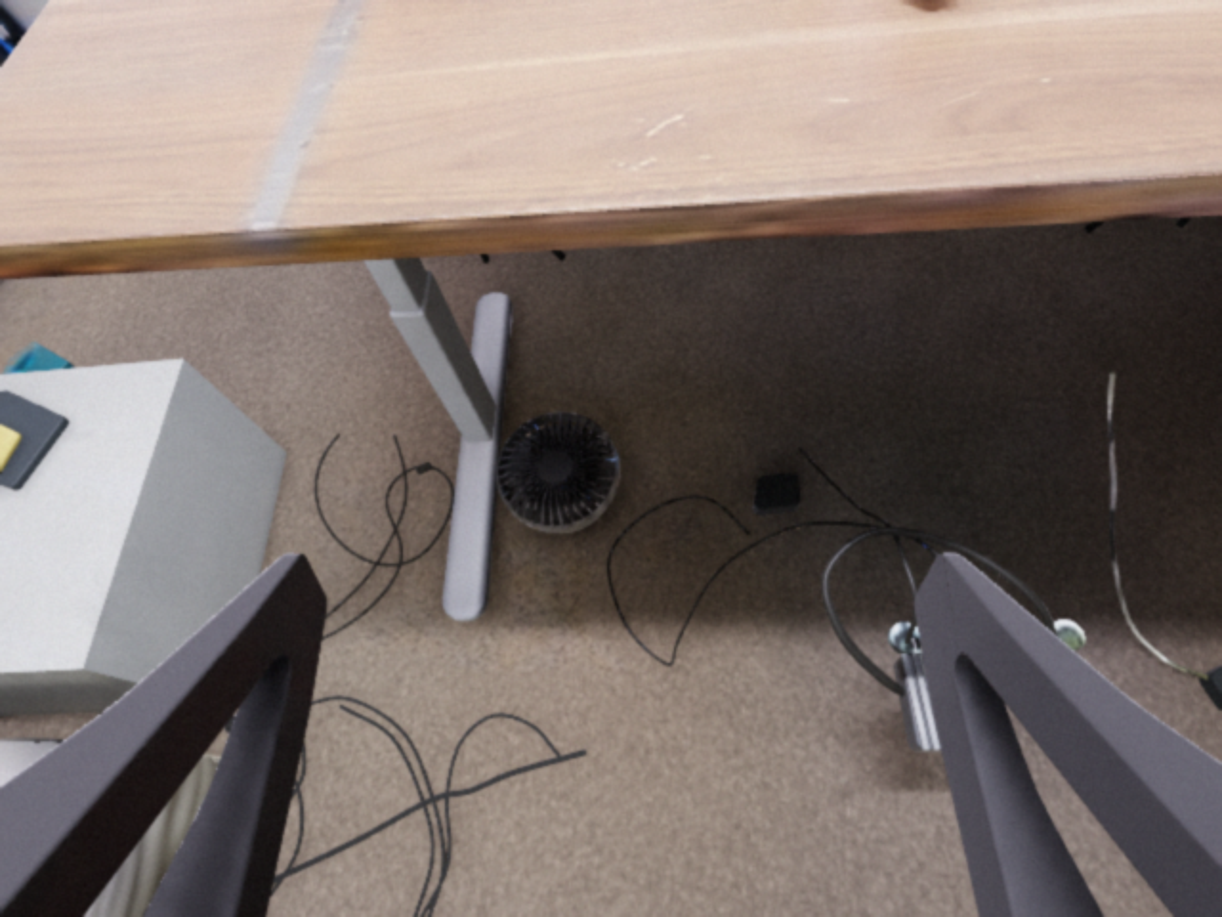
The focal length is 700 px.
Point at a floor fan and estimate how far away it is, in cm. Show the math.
Position in the image: (550, 497)
Opposite edges: (496, 472), (620, 472)
Apparent size = 620 - 496 = 124 px
Real size ≈ 21.3 cm
Depth = focal length · real size / apparent size = 700 · 21.3 / 124 = 120.2 cm
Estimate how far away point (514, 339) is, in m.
1.393
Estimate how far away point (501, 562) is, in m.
1.172
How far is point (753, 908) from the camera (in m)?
0.908
